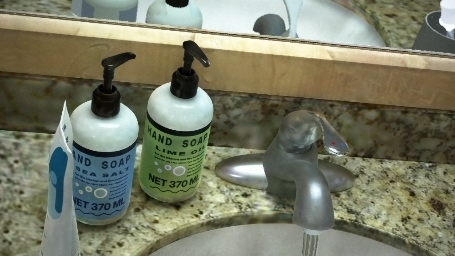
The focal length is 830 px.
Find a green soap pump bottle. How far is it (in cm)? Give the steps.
Pixel: (164, 177)
Opposite edges: (143, 138), (206, 148)
Size in pixels = √((206 - 143)² + (148 - 138)²) = 64 px
True size ≈ 6.6 cm
Depth = focal length · true size / size in pixels = 830 · 6.6 / 64 = 85.6 cm
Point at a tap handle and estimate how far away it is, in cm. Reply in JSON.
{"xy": [293, 134], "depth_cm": 89.0}
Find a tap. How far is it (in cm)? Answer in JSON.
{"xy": [275, 169], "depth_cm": 91.5}
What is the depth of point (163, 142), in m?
0.837
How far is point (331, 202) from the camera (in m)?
0.827
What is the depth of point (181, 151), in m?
0.842
